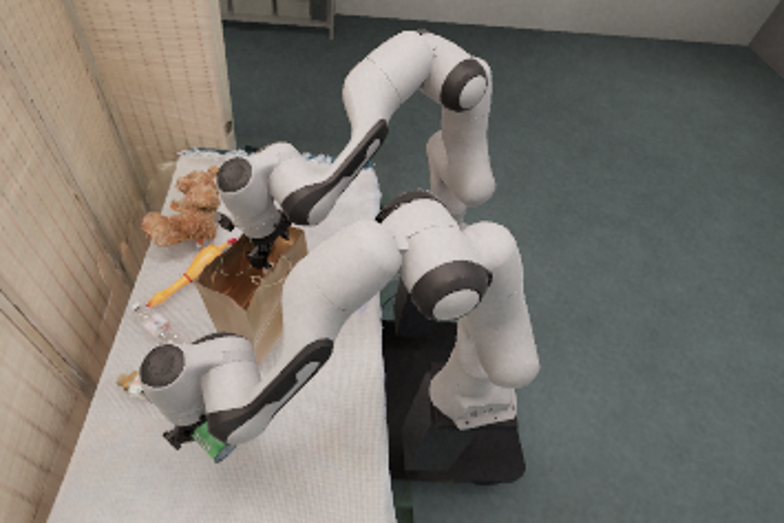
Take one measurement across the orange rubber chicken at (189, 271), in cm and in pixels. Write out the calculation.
Physical size ≈ 25.8 cm
Edge pixels: (151, 306), (219, 245)
Size in pixels = √((219 - 151)² + (306 - 245)²) = 91 px
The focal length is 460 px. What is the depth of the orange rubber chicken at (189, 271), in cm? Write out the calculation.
Depth = focal length · physical size / size in pixels = 460 · 25.8 / 91 = 130.4 cm
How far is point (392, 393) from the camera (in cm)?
180.2
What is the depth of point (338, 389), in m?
1.193
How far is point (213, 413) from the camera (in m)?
0.703
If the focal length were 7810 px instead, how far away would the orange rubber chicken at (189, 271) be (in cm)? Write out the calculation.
Depth = focal length · physical size / size in pixels = 7810 · 25.8 / 91 = 2214.3 cm
